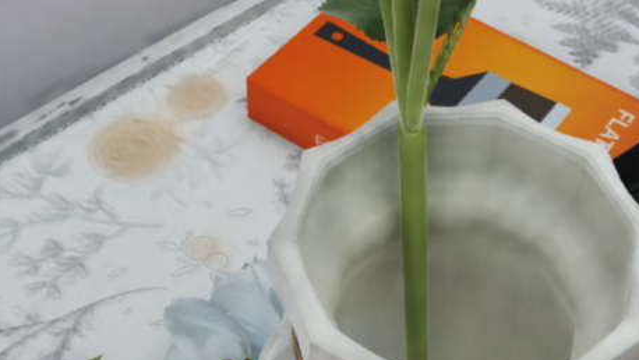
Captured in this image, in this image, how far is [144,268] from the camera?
1.637ft

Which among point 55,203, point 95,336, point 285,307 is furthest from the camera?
point 55,203

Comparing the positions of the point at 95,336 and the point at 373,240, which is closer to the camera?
the point at 373,240

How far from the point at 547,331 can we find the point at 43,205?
302mm

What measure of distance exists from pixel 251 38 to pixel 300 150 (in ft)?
0.255

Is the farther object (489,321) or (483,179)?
(489,321)

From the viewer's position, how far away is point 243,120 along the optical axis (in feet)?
1.816

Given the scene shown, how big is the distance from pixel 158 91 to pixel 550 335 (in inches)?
12.98

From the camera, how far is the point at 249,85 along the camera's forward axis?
53.6 cm

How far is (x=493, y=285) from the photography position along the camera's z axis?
27.0 cm

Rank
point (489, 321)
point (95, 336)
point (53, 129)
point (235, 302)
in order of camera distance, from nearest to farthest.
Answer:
point (489, 321), point (235, 302), point (95, 336), point (53, 129)

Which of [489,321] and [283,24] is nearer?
[489,321]

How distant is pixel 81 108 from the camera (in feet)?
1.923

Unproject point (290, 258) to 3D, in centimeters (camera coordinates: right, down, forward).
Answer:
(-0.5, 1.3, 20.3)

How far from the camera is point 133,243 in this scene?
507 millimetres

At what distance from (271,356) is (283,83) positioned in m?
0.306

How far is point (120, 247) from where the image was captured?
506 millimetres

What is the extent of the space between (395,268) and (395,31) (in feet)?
0.254

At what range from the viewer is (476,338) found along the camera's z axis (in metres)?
0.294

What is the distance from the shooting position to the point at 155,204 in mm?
521

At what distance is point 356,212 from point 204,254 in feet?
0.915

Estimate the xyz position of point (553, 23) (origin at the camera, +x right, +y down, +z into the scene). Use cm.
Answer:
(12.0, -8.0, 60.1)

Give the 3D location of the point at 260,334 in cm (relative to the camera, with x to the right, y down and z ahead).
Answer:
(-1.9, 5.0, 39.1)
